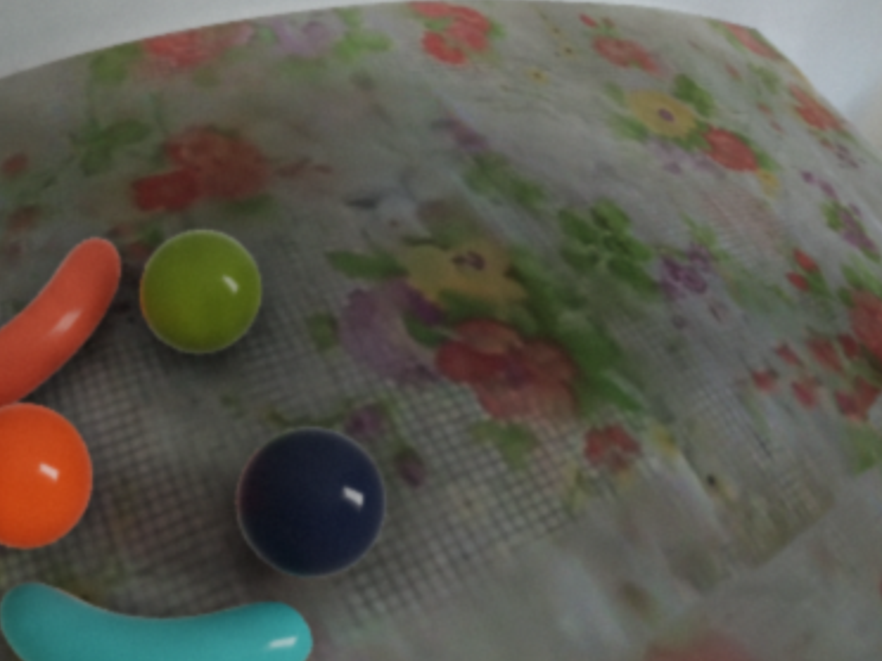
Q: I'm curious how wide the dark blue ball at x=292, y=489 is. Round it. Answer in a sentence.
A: For the dark blue ball at x=292, y=489, the width is 3 cm.
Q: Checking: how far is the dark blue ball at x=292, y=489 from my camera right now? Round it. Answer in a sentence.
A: The distance from the camera to the dark blue ball at x=292, y=489 comes out to 12 cm.
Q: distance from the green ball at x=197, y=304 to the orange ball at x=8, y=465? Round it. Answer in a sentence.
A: The real-world distance between the green ball at x=197, y=304 and the orange ball at x=8, y=465 is approximately 6 cm.
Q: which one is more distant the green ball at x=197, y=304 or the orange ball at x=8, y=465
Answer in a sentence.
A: In this photo, of the green ball at x=197, y=304 and the orange ball at x=8, y=465, the more distant one is the green ball.
